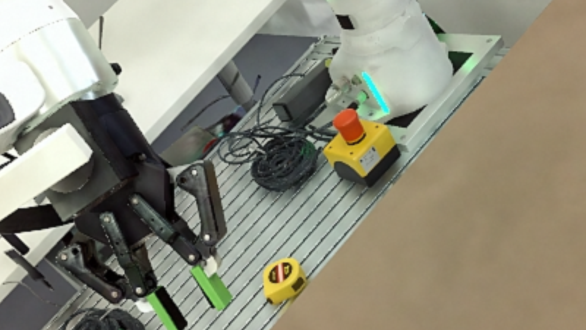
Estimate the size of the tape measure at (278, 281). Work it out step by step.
Real size: about 6.0 cm
Endpoints: (264, 289), (303, 269)
Size in the image = sqrt((303 - 264)^2 + (289 - 269)^2) = 44 px
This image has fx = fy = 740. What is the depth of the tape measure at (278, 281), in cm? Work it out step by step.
Distance = focal length * real size / size in the image = 740 * 6.0 / 44 = 100.9 cm
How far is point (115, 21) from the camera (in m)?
1.88
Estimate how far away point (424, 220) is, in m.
0.79
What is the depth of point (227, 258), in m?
1.17
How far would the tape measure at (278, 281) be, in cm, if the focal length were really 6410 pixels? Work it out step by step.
Distance = focal length * real size / size in the image = 6410 * 6.0 / 44 = 874.1 cm
